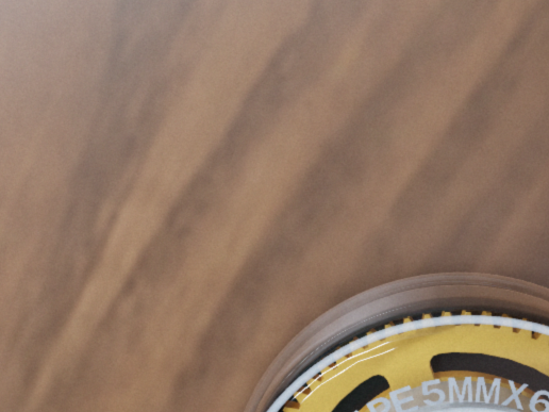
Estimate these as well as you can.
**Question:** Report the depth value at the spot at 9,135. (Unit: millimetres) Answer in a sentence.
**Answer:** The spot at 9,135 is at a depth of 98 mm.

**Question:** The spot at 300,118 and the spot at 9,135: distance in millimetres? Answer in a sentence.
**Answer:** The 3D distance between the spot at 300,118 and the spot at 9,135 comes to 31 mm.

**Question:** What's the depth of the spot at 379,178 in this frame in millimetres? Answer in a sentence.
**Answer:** The camera sees the spot at 379,178 at a depth of 94 mm.

